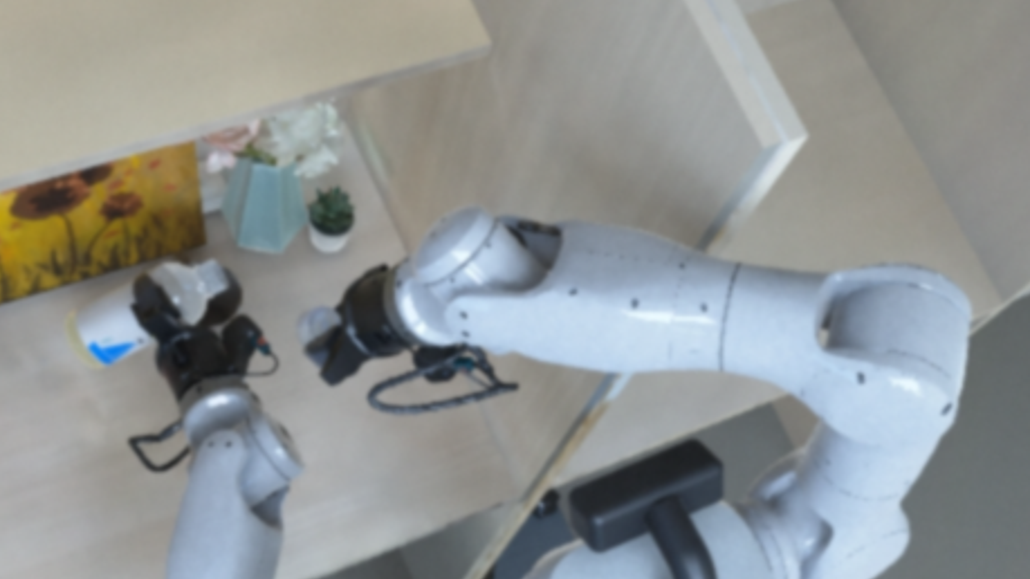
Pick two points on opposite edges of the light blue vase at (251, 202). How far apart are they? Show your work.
Physical span: about 10.2 cm
Edge pixels: (222, 199), (304, 210)
Apparent span = sqrt((304 - 222)^2 + (210 - 199)^2) = 83 px
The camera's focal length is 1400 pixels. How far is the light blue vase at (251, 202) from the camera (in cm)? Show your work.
Depth = focal length * physical span / apparent span = 1400 * 10.2 / 83 = 172.0 cm
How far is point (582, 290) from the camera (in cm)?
101.8
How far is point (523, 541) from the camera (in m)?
2.498
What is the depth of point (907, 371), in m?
0.970
